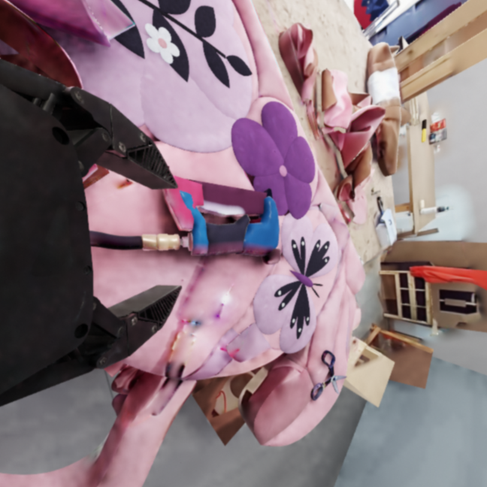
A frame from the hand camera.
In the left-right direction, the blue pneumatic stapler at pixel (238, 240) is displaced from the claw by 5.9 cm right.
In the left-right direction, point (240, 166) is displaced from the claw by 5.7 cm right.
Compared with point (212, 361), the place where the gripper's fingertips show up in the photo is higher.
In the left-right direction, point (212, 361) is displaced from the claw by 1.0 cm right.
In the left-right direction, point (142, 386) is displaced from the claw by 10.8 cm left.
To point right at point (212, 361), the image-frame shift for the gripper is down.
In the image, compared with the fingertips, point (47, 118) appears higher.
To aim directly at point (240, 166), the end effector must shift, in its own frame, up.
